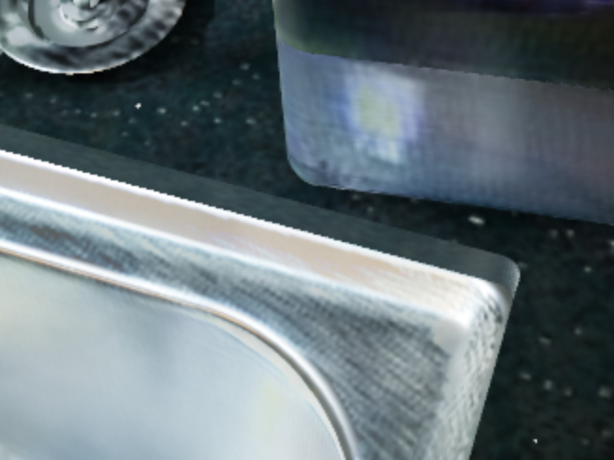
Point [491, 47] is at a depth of 35 centimeters.
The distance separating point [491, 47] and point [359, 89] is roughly 4 centimeters.
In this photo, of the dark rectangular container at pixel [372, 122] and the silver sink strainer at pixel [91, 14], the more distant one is the silver sink strainer.
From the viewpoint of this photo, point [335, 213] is 43 centimeters away.
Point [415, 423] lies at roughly 42 centimeters from the camera.
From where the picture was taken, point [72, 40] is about 46 centimeters away.
